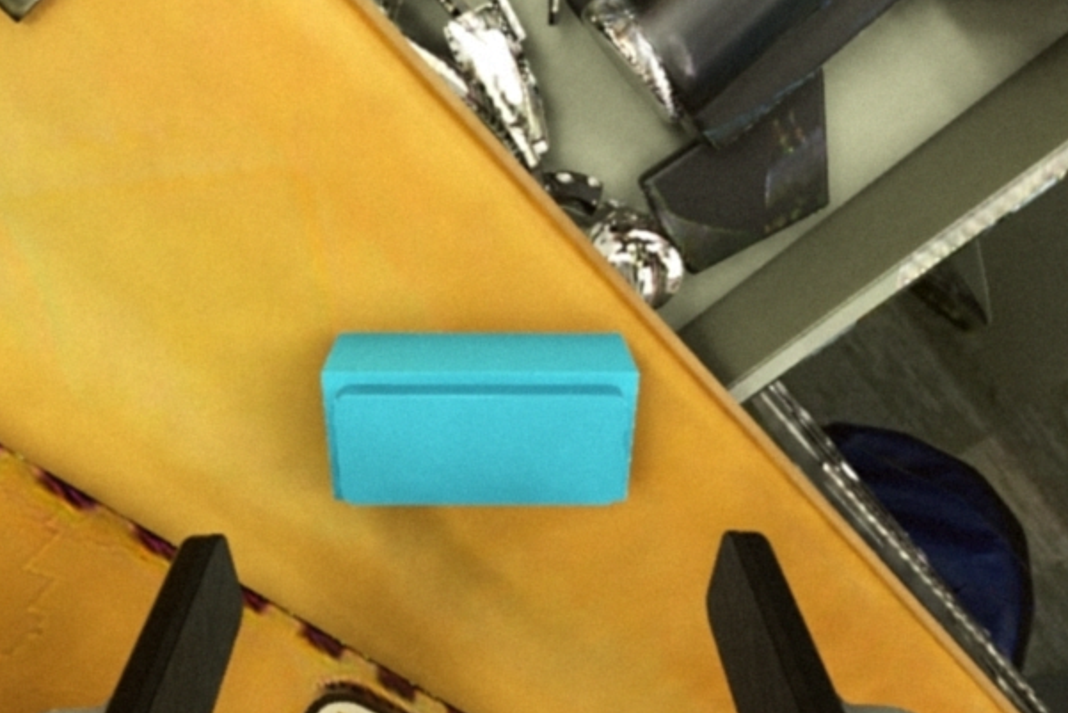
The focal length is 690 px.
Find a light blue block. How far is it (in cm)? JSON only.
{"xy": [416, 424], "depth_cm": 13.8}
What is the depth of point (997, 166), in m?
0.253
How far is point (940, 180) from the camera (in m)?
0.270
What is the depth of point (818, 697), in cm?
8.9
